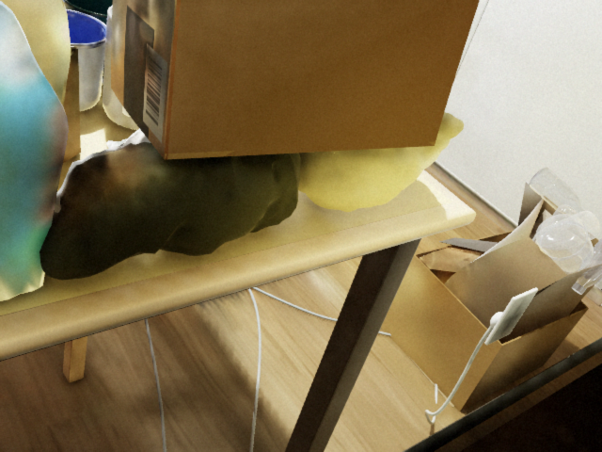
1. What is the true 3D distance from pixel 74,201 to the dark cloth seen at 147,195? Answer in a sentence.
It's about 0.055 meters.
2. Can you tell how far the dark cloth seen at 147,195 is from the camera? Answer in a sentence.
Its depth is about 0.505 meters.
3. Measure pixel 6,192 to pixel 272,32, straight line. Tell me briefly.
Somewhere around 0.232 meters.
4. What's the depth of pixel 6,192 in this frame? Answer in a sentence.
The depth is 0.442 meters.
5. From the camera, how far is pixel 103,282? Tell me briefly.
Around 0.545 meters.
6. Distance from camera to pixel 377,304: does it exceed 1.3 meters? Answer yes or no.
No.
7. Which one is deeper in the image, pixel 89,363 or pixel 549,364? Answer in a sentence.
Pixel 549,364, it's more distant.
